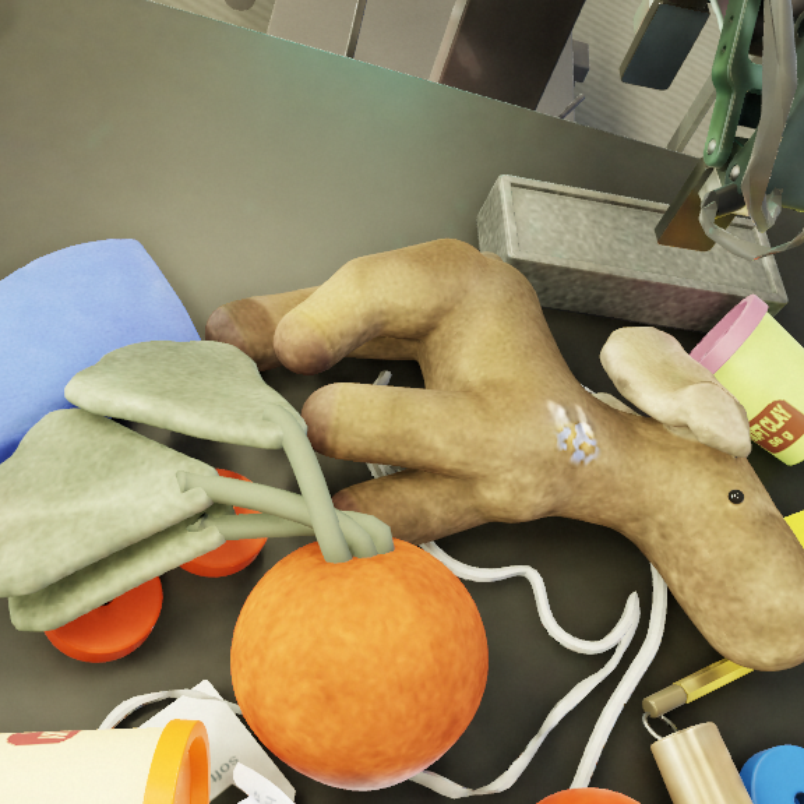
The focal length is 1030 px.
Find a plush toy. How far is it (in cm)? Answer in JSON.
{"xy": [353, 655], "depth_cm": 25.4}
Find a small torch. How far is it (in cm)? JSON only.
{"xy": [711, 780], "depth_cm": 30.9}
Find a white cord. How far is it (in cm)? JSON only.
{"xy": [623, 627], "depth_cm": 34.9}
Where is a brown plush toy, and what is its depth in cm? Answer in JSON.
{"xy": [753, 579], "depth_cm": 32.4}
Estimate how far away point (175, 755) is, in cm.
24.6
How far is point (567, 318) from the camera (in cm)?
43.6
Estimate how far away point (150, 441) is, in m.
0.298
